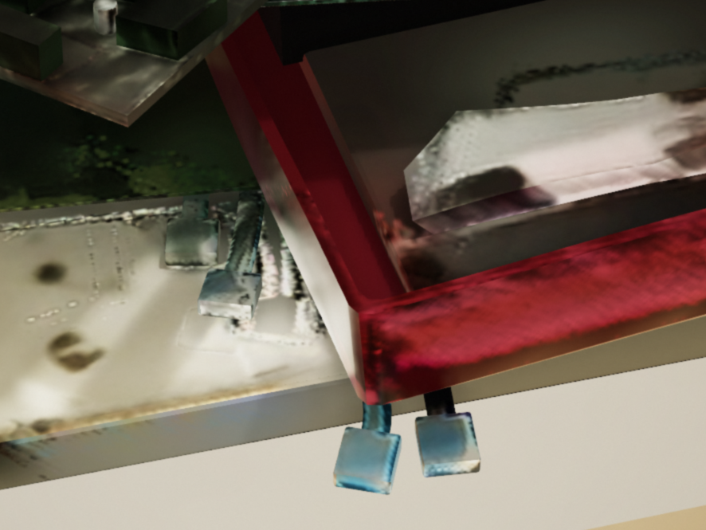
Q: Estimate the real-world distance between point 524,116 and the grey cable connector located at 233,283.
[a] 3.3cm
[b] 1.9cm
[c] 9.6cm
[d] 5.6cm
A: c
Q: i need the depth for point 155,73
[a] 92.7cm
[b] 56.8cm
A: b
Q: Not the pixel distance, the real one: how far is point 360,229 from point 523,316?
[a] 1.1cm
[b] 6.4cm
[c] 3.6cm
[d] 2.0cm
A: b
